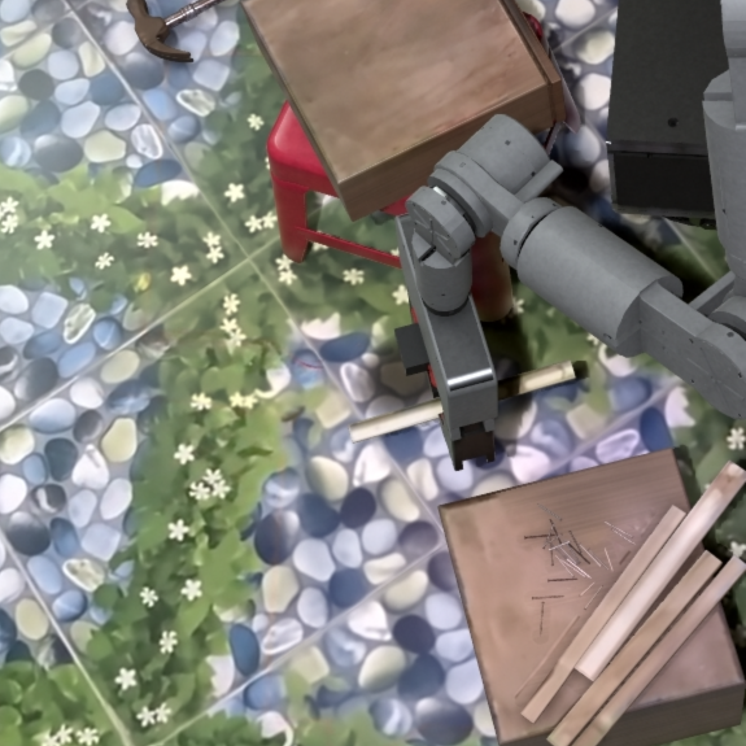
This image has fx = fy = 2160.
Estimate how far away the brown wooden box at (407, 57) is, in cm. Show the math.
Actual span ≈ 24.5 cm
Opposite edges: (293, 112), (518, 5)
Span in the image = sqrt((518 - 293)^2 + (112 - 5)^2) = 249 px
Distance from the camera = focal length * actual span / span in the image = 2160 * 24.5 / 249 = 212.5 cm
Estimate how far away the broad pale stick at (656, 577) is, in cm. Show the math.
Actual span ≈ 24.7 cm
Opposite edges: (583, 675), (740, 467)
Span in the image = sqrt((740 - 583)^2 + (675 - 467)^2) = 261 px
Distance from the camera = focal length * actual span / span in the image = 2160 * 24.7 / 261 = 204.4 cm
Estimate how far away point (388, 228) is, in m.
2.460
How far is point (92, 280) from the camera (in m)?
2.508
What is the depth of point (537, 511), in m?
2.059
